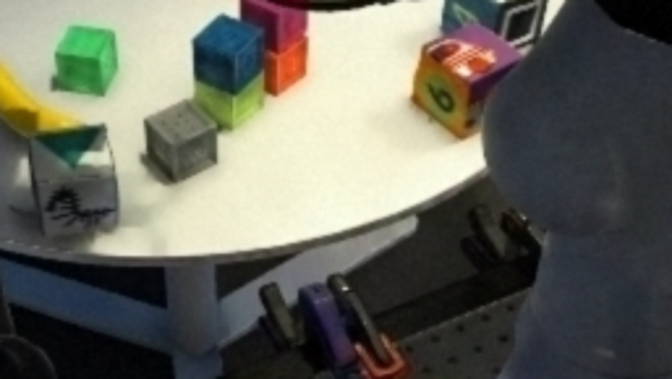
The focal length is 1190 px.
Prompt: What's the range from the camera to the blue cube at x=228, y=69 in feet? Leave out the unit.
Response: 4

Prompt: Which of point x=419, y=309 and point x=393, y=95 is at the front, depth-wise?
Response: point x=419, y=309

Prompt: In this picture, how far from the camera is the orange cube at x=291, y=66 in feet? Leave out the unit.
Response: 4

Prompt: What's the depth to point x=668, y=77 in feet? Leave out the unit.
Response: 2

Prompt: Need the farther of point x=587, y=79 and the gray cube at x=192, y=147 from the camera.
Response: gray cube at x=192, y=147

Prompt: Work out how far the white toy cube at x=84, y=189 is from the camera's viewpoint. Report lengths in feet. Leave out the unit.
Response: 4

